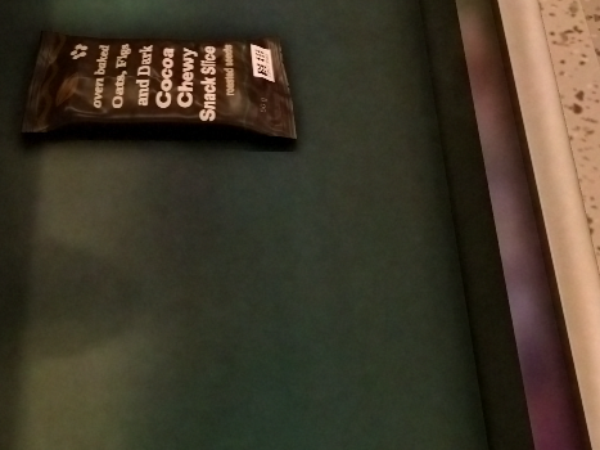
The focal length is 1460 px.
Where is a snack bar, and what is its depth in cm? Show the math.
Pixel: (75, 89)
Endpoints: (29, 82), (289, 88)
Size in the image = sqrt((289 - 29)^2 + (88 - 82)^2) = 260 px
Actual size: about 12.6 cm
Distance from the camera = focal length * actual size / size in the image = 1460 * 12.6 / 260 = 70.8 cm
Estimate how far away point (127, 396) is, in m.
0.617
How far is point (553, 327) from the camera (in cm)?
56.2
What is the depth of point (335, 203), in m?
0.692
